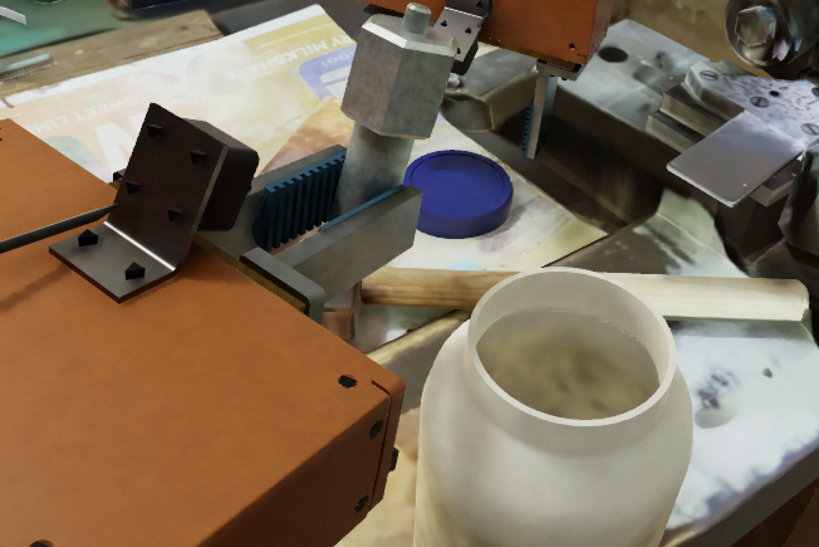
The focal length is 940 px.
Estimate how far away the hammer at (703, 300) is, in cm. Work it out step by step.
Actual size ~ 2.7 cm
Endpoints: (703, 320), (705, 276)
Size in the image = sqrt((705 - 703)**2 + (320 - 276)**2) = 44 px
Depth = focal length * actual size / size in the image = 940 * 2.7 / 44 = 57.7 cm
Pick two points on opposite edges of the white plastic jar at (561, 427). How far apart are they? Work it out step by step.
Actual size ~ 10.1 cm
Endpoints: (419, 427), (693, 427)
Size in the image = 693 - 419 = 274 px
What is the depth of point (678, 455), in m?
0.338
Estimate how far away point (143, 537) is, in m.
0.175
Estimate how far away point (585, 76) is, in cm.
69.7
